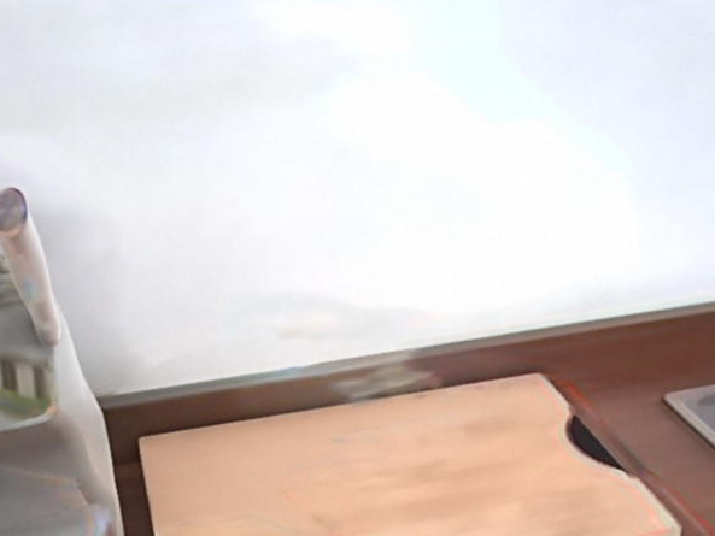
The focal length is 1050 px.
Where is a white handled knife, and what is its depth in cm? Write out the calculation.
Pixel: (24, 236)
Edge pixels: (10, 274), (45, 261)
Size in the image = √((45 - 10)² + (274 - 261)²) = 37 px
Actual size ≈ 1.8 cm
Depth = focal length · actual size / size in the image = 1050 · 1.8 / 37 = 51.1 cm
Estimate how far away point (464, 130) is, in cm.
80.4
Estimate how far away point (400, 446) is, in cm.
79.8
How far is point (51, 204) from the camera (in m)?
0.72
